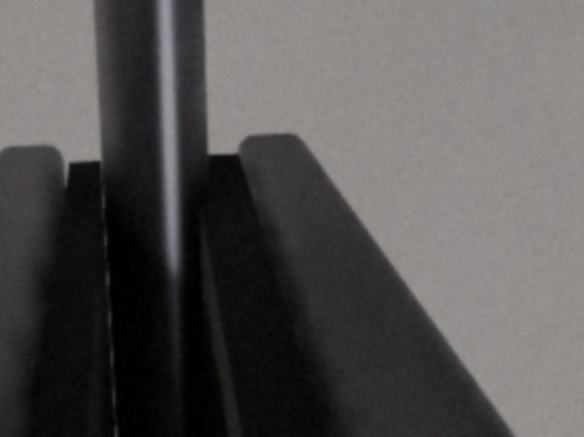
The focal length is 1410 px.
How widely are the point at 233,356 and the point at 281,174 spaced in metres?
0.02

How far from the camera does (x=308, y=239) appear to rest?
6.9cm

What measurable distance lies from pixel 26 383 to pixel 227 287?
1.4cm

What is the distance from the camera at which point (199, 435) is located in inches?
3.25

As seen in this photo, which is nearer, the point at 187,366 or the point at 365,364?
the point at 365,364

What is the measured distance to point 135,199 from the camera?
0.08 m

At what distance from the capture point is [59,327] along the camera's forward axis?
61 mm

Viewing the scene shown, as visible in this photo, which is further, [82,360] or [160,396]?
[160,396]

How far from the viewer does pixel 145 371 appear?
0.08 m

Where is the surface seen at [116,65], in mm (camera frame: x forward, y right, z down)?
(74, -9, -8)

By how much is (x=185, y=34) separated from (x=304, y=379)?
0.03 m

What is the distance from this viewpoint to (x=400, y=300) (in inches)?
2.42

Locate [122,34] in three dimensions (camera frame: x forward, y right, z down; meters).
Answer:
(0.073, -0.009, -0.010)

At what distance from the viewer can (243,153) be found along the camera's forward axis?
0.09 metres

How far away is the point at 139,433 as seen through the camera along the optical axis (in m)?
0.08

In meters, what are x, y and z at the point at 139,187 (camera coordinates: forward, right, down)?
(0.076, -0.008, -0.002)

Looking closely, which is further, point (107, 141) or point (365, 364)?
point (107, 141)

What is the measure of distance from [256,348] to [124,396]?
0.03 metres

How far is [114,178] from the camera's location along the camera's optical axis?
3.03 inches
